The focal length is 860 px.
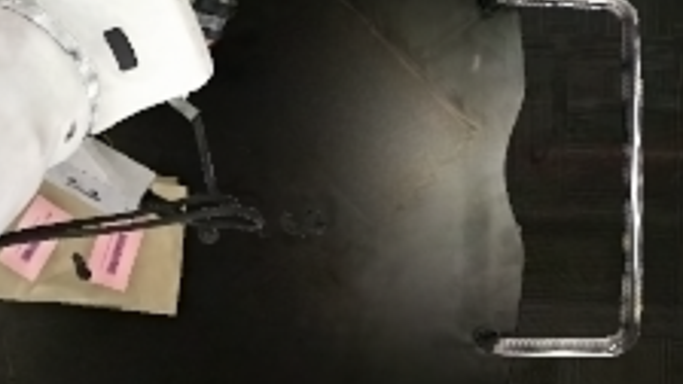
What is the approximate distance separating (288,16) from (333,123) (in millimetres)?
99

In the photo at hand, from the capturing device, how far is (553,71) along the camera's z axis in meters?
1.740

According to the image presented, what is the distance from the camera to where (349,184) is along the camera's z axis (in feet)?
2.381

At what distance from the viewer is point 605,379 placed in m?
1.781

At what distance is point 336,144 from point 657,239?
48.67 inches

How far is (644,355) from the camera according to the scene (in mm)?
1785

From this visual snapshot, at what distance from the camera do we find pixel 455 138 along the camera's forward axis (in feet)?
2.400

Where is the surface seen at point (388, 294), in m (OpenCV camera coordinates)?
(0.039, 0.084, 0.732)

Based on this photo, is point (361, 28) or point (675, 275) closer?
point (361, 28)

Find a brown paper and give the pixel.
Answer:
(160,294)

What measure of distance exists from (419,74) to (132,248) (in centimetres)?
28.0

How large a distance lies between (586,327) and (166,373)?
1235 millimetres

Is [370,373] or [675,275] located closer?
[370,373]

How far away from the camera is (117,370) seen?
71.6 centimetres

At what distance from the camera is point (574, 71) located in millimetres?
1743

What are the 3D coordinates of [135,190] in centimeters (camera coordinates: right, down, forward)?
(-11.6, -0.1, 47.9)

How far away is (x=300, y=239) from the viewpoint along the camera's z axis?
724 millimetres
